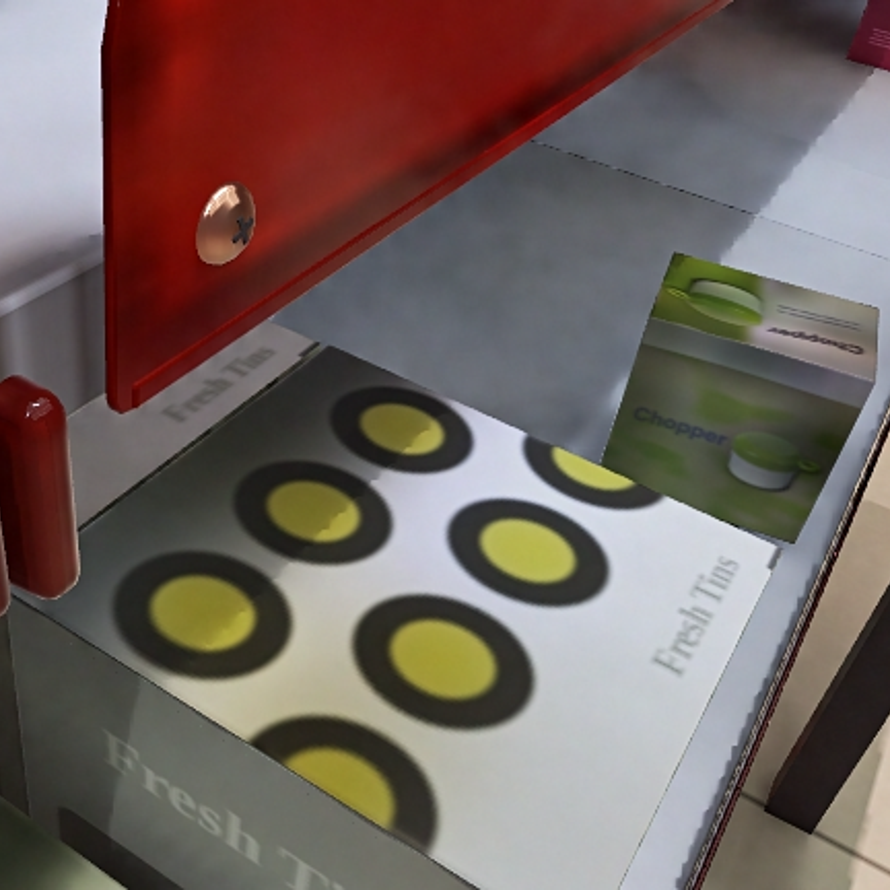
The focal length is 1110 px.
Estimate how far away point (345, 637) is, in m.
0.23
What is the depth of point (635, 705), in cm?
21.9
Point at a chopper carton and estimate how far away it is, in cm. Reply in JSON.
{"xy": [773, 421], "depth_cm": 57.0}
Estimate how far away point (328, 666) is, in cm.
21.9
